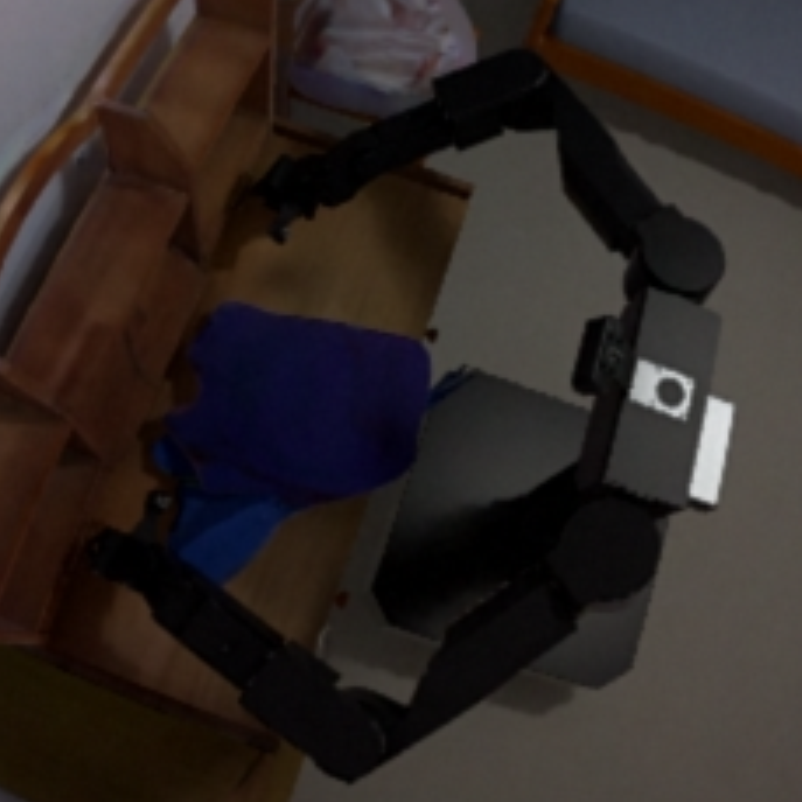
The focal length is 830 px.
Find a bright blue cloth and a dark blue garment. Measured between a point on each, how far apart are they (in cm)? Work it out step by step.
Bright blue cloth: pixel (201, 541), depth: about 110.0 cm
Dark blue garment: pixel (306, 436), depth: about 114.8 cm
Difference in the image plane: about 20.2 cm
Depth difference = 114.8 - 110.0 = 4.8 cm
Total distance = sqrt(difference in the image plane^2 + depth difference^2) = sqrt(20.2^2 + 4.8^2) = 20.8 cm
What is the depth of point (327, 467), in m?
1.133
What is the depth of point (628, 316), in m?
1.032
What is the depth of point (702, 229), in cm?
104.7
